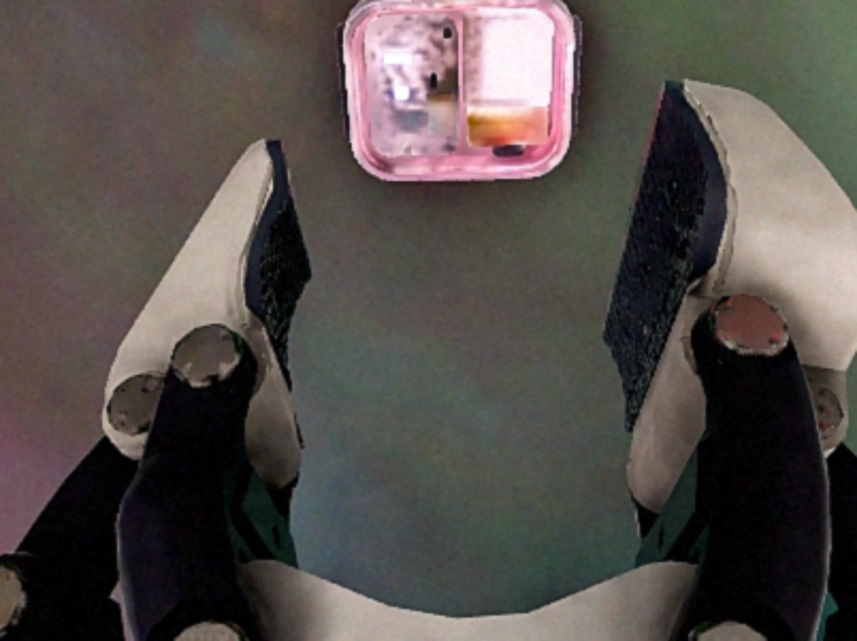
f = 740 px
the point at column 540, row 18 distance along gripper axis = 2.9 centimeters
fingers to the point at column 544, row 148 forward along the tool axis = 1.9 centimeters
the point at column 540, row 18 lateral position vs fingertips = 1.5 centimeters right
the point at column 553, row 24 separation from fingertips = 3.4 centimeters
